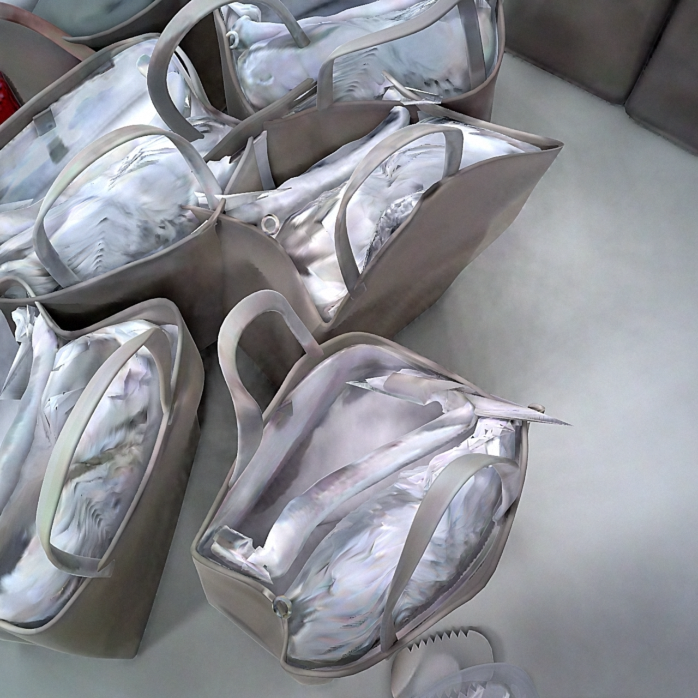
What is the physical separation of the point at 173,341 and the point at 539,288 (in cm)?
51.3

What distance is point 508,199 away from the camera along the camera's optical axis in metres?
0.971

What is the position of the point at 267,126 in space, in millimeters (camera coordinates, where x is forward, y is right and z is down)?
(901, -76, -208)

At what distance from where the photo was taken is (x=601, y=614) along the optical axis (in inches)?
41.39

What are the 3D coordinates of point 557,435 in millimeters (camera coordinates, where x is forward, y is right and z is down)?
(1121, 241, 100)

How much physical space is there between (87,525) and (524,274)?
0.637 m

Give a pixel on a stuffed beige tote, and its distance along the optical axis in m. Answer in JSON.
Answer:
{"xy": [344, 269], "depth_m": 0.816}

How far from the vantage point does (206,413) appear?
3.692 feet

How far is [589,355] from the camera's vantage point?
1157mm

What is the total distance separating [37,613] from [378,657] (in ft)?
0.887

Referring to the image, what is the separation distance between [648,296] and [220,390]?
533 mm

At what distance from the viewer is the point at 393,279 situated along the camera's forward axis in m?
0.941

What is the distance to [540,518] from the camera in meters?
1.087

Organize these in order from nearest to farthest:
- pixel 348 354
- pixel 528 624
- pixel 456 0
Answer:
pixel 456 0 → pixel 348 354 → pixel 528 624

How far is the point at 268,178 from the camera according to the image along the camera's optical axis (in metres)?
0.948

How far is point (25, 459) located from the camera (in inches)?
31.96

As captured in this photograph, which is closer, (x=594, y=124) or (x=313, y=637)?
(x=313, y=637)

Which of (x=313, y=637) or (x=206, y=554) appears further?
(x=206, y=554)
